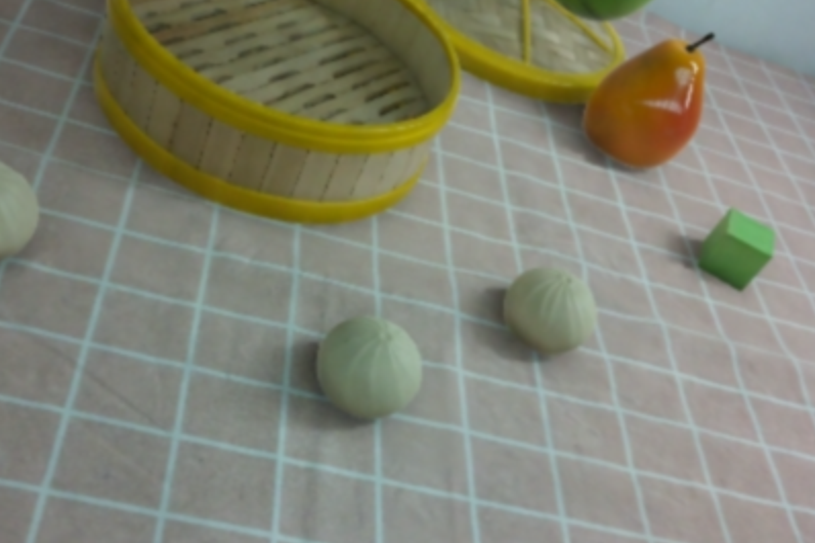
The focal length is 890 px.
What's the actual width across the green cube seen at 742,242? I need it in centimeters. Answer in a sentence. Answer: The physical width of the green cube seen at 742,242 comes out to 4.5 cm.
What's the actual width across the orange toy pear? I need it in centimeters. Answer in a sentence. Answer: The physical width of the orange toy pear comes out to 7.5 cm.
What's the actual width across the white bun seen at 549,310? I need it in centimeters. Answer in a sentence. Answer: The physical width of the white bun seen at 549,310 comes out to 5.1 cm.
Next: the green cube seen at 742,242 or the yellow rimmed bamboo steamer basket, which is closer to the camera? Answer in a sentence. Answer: Checking the green cube seen at 742,242 against the yellow rimmed bamboo steamer basket, the one with less depth is the yellow rimmed bamboo steamer basket.
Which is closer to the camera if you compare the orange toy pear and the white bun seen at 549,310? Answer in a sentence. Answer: Of the two, the orange toy pear and the white bun seen at 549,310, the one nearest the camera is the white bun.
